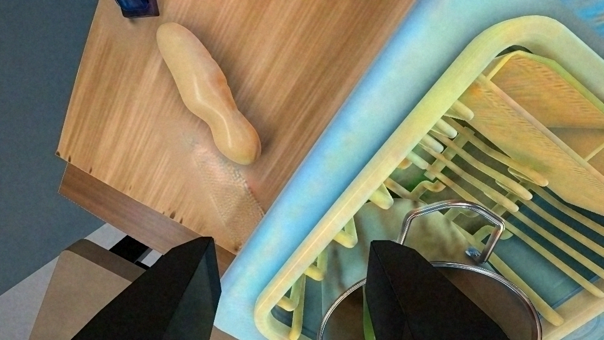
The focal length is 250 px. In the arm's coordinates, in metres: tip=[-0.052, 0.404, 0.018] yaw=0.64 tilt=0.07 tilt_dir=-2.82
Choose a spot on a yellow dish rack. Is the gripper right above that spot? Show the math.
Yellow dish rack: pixel (560, 154)
Where the gripper would land: (302, 200)
Offset right in the picture ≈ 0.101 m
Offset up in the picture ≈ 0.026 m
Picture right, in the arm's axes = (cos(yaw), sin(yaw)) = (cos(0.64), sin(0.64)) = (0.802, 0.597)
Picture up, in the arm's axes = (-sin(yaw), cos(yaw)) = (-0.597, 0.802)
Move = offset right * picture right + offset up * picture up = 0.101 * (0.802, 0.597) + 0.026 * (-0.597, 0.802) = (0.065, 0.081) m
New position = tip + move = (-0.052, 0.404) + (0.065, 0.081) = (0.013, 0.485) m
Distance to move = sqrt(0.065^2 + 0.081^2) = 0.104 m
Lined up (within 0.02 m)? 0.104 >= 0.02, so no
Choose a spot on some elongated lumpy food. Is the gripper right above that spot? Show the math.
Elongated lumpy food: pixel (182, 48)
Where the gripper would land: (302, 200)
Offset right in the picture ≈ -0.074 m
Offset up in the picture ≈ 0.070 m
Picture right, in the arm's axes = (cos(yaw), sin(yaw)) = (cos(0.64), sin(0.64)) = (0.802, 0.597)
Picture up, in the arm's axes = (-sin(yaw), cos(yaw)) = (-0.597, 0.802)
Move = offset right * picture right + offset up * picture up = -0.074 * (0.802, 0.597) + 0.070 * (-0.597, 0.802) = (-0.101, 0.012) m
New position = tip + move = (-0.052, 0.404) + (-0.101, 0.012) = (-0.153, 0.416) m
Distance to move = sqrt((-0.101)^2 + 0.012^2) = 0.102 m
Lined up (within 0.02 m)? 0.102 >= 0.02, so no
